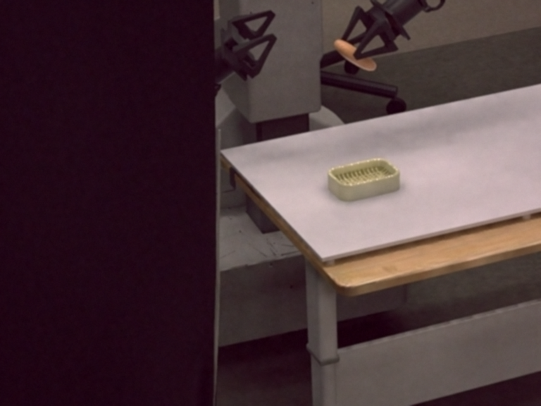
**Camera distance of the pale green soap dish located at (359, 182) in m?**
about 3.03 m

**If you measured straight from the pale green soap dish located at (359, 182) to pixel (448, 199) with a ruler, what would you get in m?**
about 0.16 m

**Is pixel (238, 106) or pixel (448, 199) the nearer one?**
pixel (448, 199)

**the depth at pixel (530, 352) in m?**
about 3.24 m

